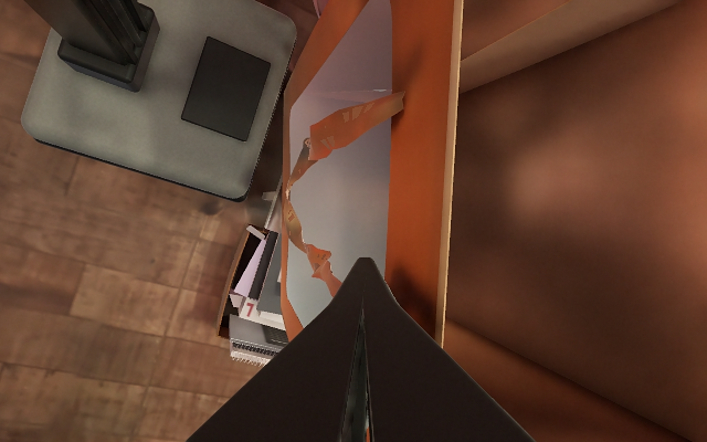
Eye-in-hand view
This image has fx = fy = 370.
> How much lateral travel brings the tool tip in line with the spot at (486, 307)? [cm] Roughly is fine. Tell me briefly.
Looks like 11 cm right.
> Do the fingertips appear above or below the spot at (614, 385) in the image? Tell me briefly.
The fingertips appear above the spot at (614, 385) in the image.
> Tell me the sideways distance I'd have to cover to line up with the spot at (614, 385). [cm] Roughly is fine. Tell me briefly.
14 cm right, approximately.
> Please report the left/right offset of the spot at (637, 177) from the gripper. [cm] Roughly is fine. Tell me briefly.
Just about 15 cm right.
